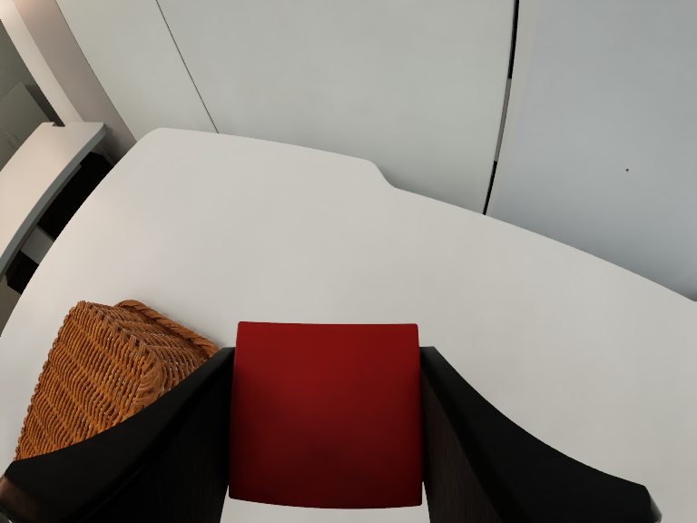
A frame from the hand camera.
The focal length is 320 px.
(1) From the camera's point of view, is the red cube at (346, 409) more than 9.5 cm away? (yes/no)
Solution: No.
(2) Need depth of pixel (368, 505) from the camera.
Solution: ~6.0 cm.
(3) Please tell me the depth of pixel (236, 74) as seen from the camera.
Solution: ~31.3 cm.
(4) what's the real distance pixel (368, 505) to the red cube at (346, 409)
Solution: ~2.5 cm.
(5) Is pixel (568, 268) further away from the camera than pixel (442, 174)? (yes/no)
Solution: No.
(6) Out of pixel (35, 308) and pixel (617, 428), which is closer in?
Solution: Pixel (617, 428).
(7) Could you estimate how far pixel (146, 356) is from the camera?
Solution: ~17.6 cm.
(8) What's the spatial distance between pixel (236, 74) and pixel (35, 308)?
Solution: ~45.0 cm.
